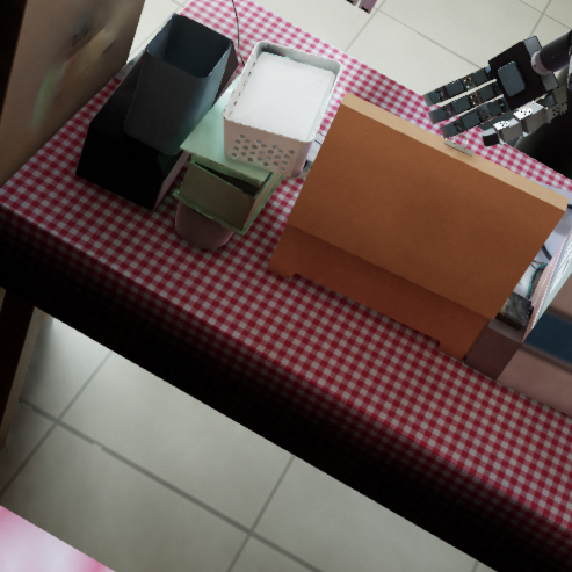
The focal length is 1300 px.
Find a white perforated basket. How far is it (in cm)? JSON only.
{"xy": [233, 136], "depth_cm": 192.1}
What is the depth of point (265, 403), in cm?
202.9
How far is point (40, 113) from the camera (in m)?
2.008
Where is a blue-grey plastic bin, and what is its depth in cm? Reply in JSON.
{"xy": [190, 55], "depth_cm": 203.4}
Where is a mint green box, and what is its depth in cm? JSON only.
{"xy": [223, 193], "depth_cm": 196.7}
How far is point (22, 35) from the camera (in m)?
1.764
